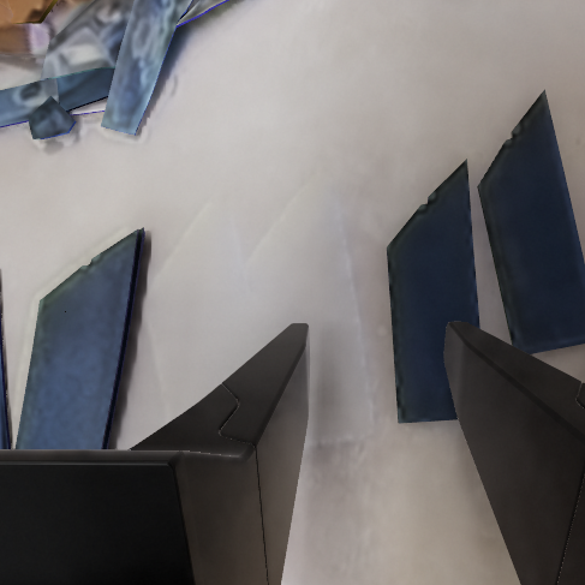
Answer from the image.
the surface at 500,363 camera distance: 8.2 cm
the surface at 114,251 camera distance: 12.7 cm
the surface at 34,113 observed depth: 13.4 cm
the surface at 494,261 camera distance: 12.5 cm
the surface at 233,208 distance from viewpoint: 13.2 cm
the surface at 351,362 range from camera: 12.8 cm
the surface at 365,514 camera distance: 12.7 cm
